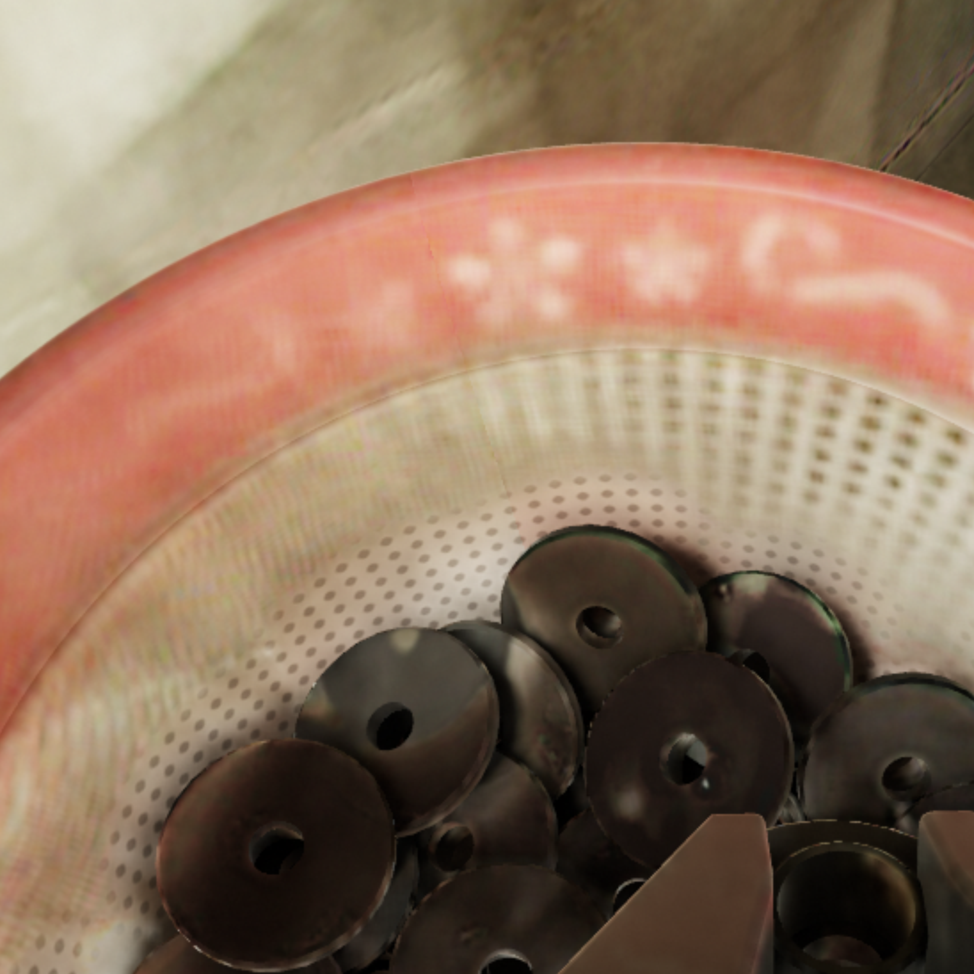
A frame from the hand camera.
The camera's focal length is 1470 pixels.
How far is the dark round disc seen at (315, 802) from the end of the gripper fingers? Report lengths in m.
about 0.104 metres
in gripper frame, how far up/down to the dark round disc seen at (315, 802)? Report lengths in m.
0.033 metres down
